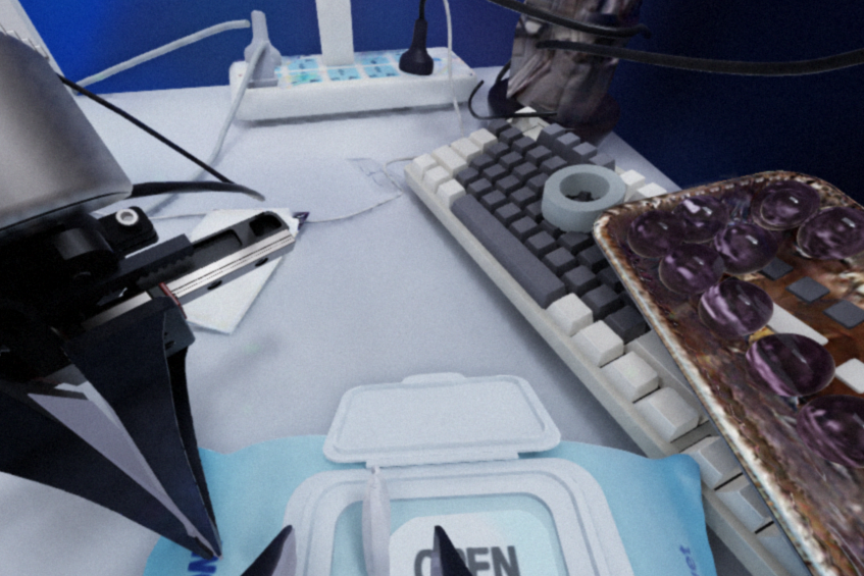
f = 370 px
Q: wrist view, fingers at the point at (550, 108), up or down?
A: Up.
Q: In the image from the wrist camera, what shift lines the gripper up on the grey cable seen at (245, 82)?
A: 5.4 inches to the left / 8.0 inches up.
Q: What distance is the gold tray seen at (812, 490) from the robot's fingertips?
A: About 6.2 inches.
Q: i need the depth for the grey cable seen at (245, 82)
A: About 14.1 inches.
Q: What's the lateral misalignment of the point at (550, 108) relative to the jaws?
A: 6.1 inches to the right.
